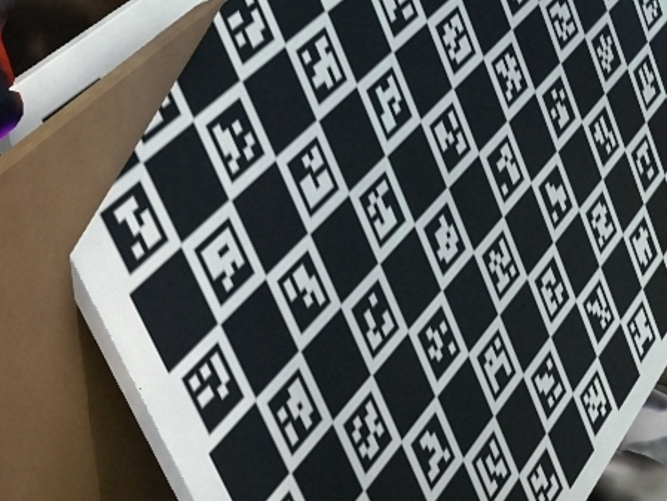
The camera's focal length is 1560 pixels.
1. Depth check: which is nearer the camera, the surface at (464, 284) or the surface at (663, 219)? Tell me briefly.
The nearer one is the surface at (464, 284).
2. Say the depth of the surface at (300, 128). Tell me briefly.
Somewhere near 36.9 centimeters.
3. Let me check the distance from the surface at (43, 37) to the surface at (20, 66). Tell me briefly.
Around 1.2 centimeters.
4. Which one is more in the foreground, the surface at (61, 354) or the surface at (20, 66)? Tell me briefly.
The surface at (61, 354) is nearer the lens.
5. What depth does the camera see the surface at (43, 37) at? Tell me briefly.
The camera is 40.4 centimeters from the surface at (43, 37).
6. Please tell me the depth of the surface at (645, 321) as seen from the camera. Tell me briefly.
I'd estimate 50.2 centimeters.
